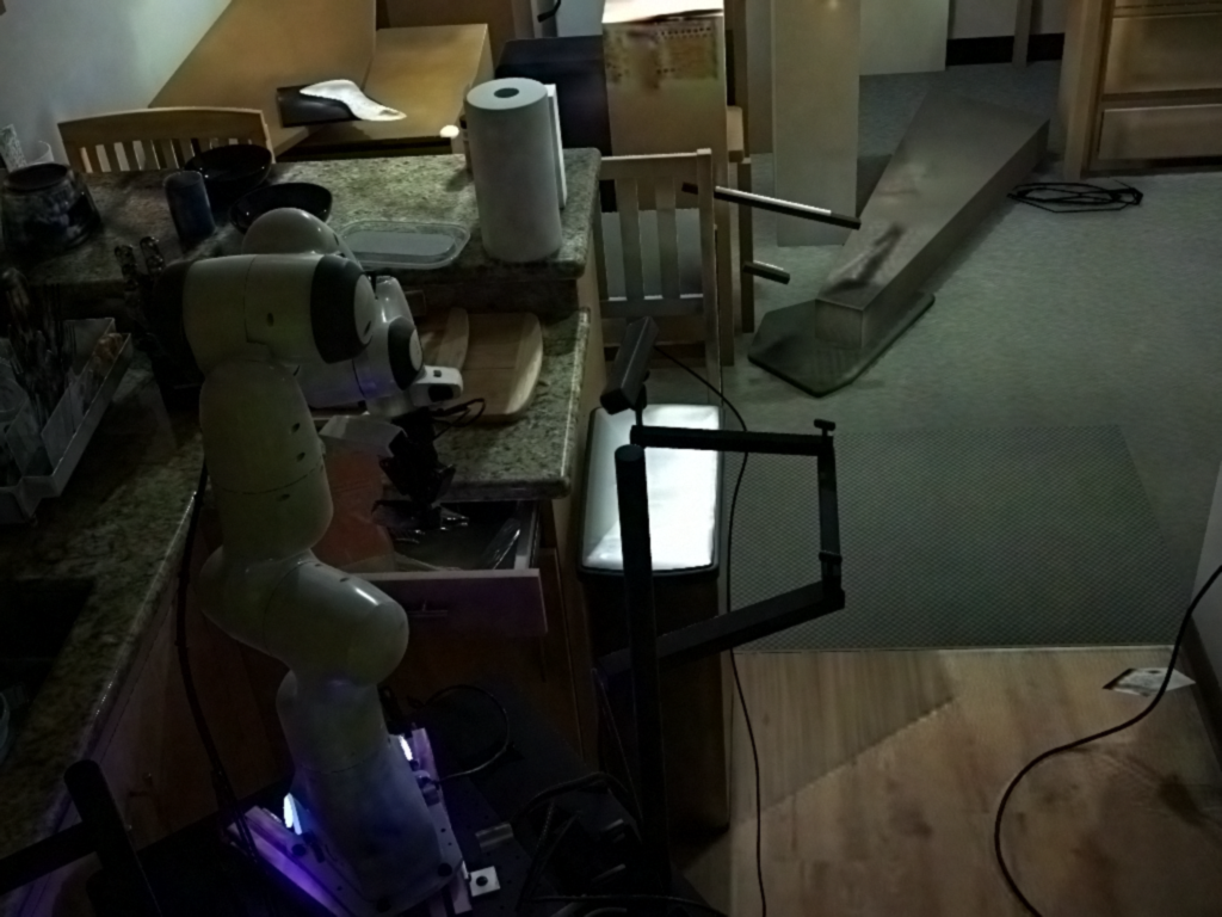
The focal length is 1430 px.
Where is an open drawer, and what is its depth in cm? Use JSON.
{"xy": [452, 605], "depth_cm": 208.0}
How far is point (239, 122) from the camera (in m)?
2.936
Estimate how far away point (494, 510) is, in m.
2.264
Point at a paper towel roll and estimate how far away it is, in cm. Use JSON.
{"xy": [499, 182], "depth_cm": 238.1}
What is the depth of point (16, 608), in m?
2.080
